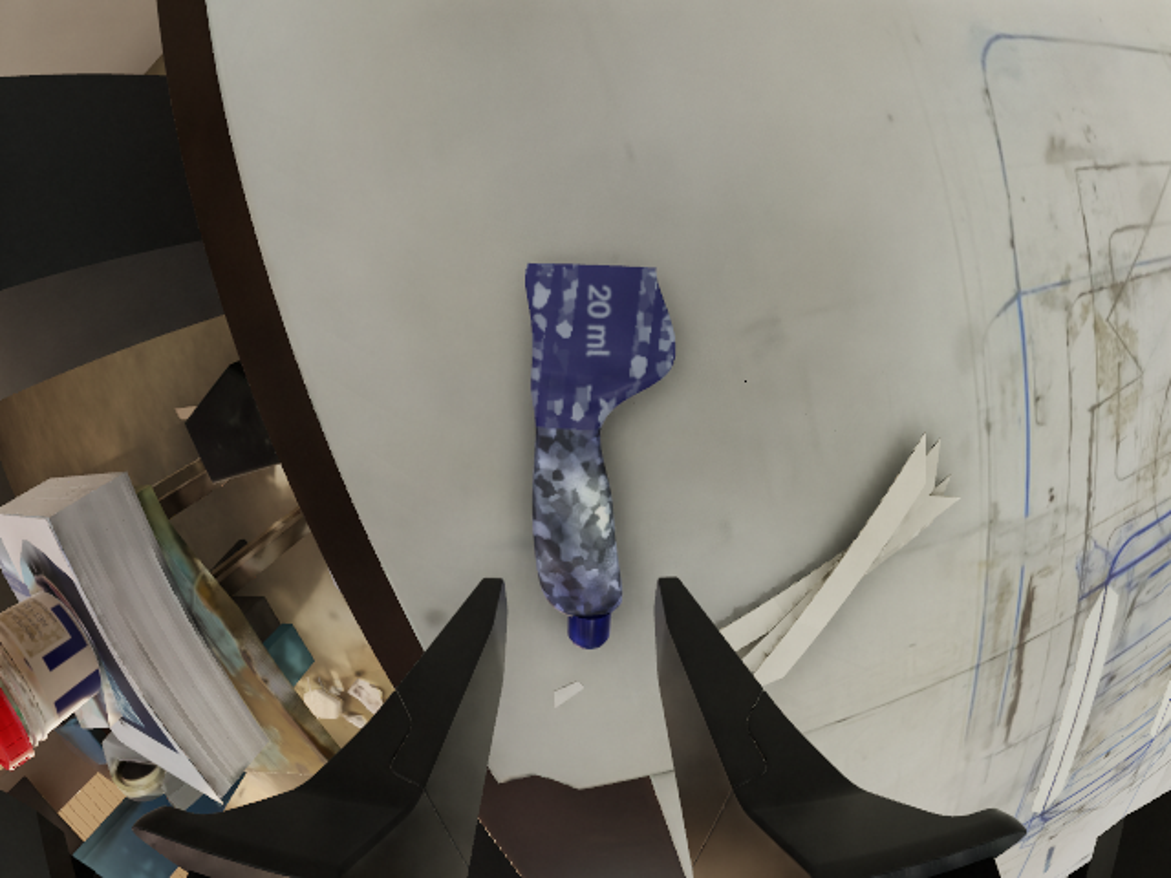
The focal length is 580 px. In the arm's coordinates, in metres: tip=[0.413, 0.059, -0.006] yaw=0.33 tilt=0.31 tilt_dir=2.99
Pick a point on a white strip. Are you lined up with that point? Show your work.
White strip: at (811, 630)
Where the gripper would land: (607, 538)
Offset right in the image ~ 0.054 m
Offset up in the image ~ -0.030 m
Image right, in the arm's axes = (cos(yaw), sin(yaw)) = (cos(0.33), sin(0.33)) = (0.946, 0.324)
Image up, in the arm's axes = (-sin(yaw), cos(yaw)) = (-0.324, 0.946)
Move = offset right * image right + offset up * image up = 0.054 * (0.946, 0.324) + (-0.030) * (-0.324, 0.946) = (0.061, -0.011) m
Target = tip + move = (0.413, 0.059) + (0.061, -0.011) = (0.474, 0.048) m
Length of the move = sqrt(0.061**2 + (-0.011)**2) = 0.062 m
Lined up (within 0.02 m)? 0.062 >= 0.02, so no
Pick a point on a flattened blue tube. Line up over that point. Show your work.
Flattened blue tube: at (619, 313)
Where the gripper would land: (607, 538)
Offset right in the image ~ -0.001 m
Offset up in the image ~ 0.051 m
Image right, in the arm's axes = (cos(yaw), sin(yaw)) = (cos(0.33), sin(0.33)) = (0.946, 0.324)
Image up, in the arm's axes = (-sin(yaw), cos(yaw)) = (-0.324, 0.946)
Move = offset right * image right + offset up * image up = -0.001 * (0.946, 0.324) + 0.051 * (-0.324, 0.946) = (-0.017, 0.048) m
Target = tip + move = (0.413, 0.059) + (-0.017, 0.048) = (0.396, 0.107) m
Length of the move = sqrt((-0.017)**2 + 0.048**2) = 0.051 m
Lined up before moving (within 0.02 m)? 0.051 >= 0.02, so no
